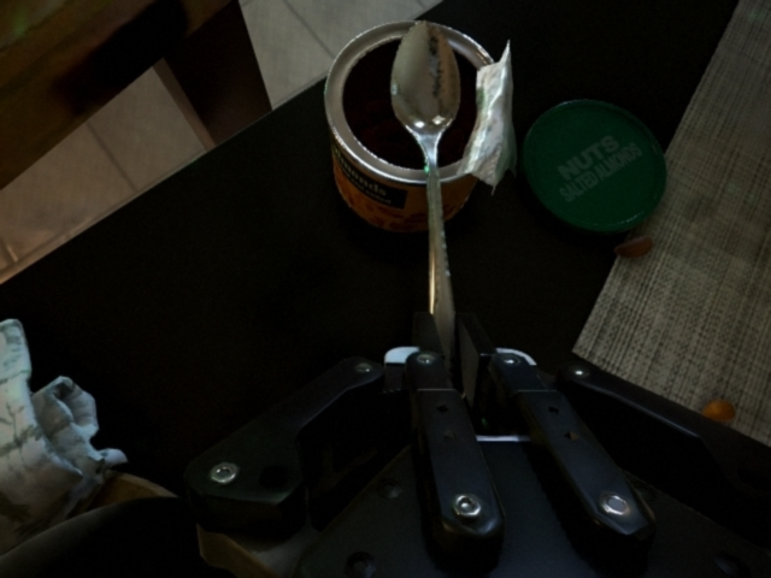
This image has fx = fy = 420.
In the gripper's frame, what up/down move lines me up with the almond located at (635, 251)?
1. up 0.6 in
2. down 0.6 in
1.

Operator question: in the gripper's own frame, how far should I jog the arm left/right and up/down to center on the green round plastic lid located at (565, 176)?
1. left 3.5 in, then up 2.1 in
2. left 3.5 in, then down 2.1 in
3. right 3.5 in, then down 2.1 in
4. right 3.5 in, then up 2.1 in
4.

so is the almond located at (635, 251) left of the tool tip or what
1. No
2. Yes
1.

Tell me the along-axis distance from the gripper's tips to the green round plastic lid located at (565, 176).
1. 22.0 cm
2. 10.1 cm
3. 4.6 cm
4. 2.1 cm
2.

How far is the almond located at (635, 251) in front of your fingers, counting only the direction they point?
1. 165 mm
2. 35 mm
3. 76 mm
3.

